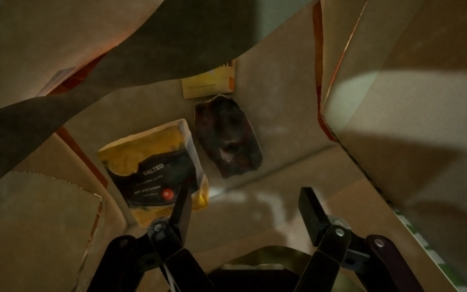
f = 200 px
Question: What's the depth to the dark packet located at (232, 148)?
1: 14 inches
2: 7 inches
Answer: 1: 14 inches

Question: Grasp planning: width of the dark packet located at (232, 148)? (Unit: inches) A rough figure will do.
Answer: 4 inches

